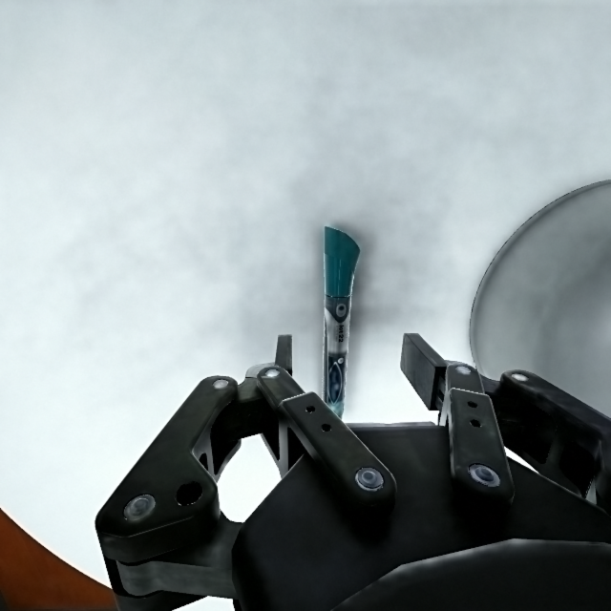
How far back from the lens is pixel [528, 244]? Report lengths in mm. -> 183 mm.
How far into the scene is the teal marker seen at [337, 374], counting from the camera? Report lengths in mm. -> 203 mm.
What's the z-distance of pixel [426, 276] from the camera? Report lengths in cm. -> 20.3 cm.
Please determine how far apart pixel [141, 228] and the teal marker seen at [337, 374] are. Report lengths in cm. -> 14.9 cm.
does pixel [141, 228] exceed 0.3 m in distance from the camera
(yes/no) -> No.
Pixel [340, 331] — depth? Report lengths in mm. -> 193 mm.
